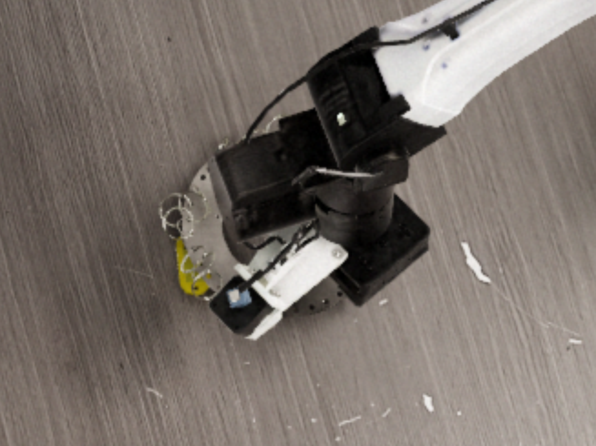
(1) How far is the spot at 59,301 from where the picture was taken? (in feet)
Solution: around 10.2 feet
(2) From this vantage point, how far off is the spot at 11,290? (in feet)
Solution: around 10.2 feet
(3) Estimate how far from the lens the spot at 409,184 is. (in feet)
Solution: around 10.4 feet
(4) Quick one: depth of the flat metal ring located at 199,215? (in feet)
Solution: around 10.3 feet
